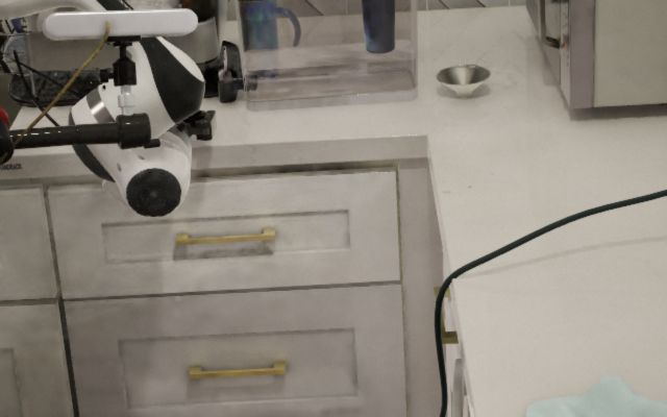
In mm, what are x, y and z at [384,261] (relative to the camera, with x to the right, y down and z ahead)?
(77, 80, 2315)

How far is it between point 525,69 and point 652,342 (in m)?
0.930

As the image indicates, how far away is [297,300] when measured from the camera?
2.340m

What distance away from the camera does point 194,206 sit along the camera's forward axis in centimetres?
227.4

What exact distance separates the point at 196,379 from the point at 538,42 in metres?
0.816

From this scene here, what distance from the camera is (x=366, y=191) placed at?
7.442 ft

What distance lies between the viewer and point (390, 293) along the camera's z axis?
7.661 ft

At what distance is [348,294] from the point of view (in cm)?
233.6

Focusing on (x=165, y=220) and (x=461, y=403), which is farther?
(x=165, y=220)

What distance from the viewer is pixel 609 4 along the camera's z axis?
2.151 m

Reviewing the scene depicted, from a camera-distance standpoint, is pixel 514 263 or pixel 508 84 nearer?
pixel 514 263

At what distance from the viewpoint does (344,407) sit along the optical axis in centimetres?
241.5

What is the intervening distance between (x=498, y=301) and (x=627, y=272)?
167 millimetres

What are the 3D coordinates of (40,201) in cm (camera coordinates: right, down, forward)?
(-43.9, -1.0, 227.6)

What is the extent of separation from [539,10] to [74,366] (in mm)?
903

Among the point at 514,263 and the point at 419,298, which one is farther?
the point at 419,298

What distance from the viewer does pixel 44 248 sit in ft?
7.569
